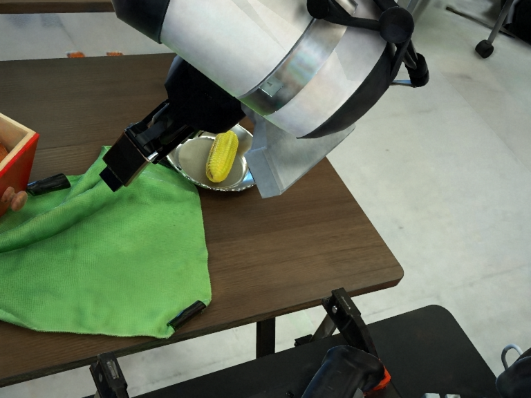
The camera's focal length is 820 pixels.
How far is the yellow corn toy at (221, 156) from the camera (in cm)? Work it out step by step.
Physical size ~ 3.3 cm
Edges: (209, 152), (233, 160)
Size in the image = sqrt((233 - 209)**2 + (160 - 152)**2) = 25 px
Distance = focal length * physical size / size in the image = 820 * 3.3 / 25 = 108.2 cm
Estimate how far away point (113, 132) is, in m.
1.035
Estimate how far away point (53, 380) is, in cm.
155.2
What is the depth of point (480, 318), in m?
2.056
